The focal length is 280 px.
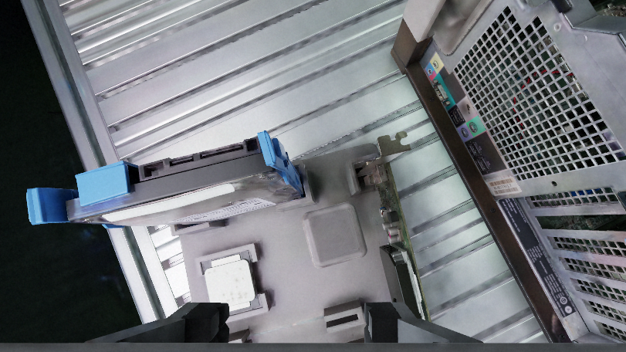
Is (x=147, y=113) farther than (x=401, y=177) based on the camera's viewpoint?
Yes

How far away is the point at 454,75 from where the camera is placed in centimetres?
24.5

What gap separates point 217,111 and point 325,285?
0.217m

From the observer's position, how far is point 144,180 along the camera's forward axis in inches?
5.53

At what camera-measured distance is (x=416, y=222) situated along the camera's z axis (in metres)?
0.283

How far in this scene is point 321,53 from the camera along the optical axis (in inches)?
12.54

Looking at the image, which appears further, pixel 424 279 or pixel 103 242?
pixel 103 242

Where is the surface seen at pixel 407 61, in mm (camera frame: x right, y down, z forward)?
(98, -115, 282)

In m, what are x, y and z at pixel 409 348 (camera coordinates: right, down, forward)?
(0.019, 0.034, 0.052)

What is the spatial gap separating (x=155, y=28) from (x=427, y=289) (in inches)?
16.20

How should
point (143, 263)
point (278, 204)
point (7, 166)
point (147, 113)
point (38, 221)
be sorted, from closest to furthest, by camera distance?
point (38, 221) → point (278, 204) → point (143, 263) → point (147, 113) → point (7, 166)

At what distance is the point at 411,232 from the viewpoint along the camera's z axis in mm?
293

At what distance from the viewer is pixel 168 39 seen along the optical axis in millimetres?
329

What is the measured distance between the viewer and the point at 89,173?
13.8 cm

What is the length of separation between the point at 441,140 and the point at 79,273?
1.408 metres

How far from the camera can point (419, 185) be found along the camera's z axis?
30.1 cm

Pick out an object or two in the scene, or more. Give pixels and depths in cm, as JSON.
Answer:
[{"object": "hard drive", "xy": [171, 200], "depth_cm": 13.9}, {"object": "silver cpu chip", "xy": [223, 285], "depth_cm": 26.3}]

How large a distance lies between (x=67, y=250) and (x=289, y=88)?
1.314 metres
